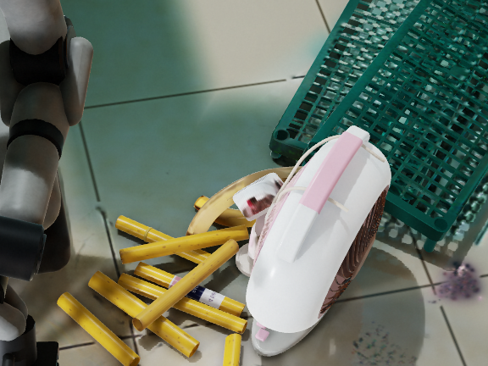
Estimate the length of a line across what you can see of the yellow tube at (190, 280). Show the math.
True span ≈ 18.2 cm
Endpoints: (134, 326), (237, 243)
Span in the image = √((237 - 134)² + (326 - 243)²) = 132 px
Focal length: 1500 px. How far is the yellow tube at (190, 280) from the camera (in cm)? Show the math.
Depth = focal length × true span / span in the image = 1500 × 18.2 / 132 = 206.8 cm
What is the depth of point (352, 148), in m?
1.81
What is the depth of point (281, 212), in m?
1.80
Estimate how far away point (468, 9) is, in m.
2.34
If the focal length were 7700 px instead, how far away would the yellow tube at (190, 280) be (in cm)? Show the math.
Depth = focal length × true span / span in the image = 7700 × 18.2 / 132 = 1061.7 cm
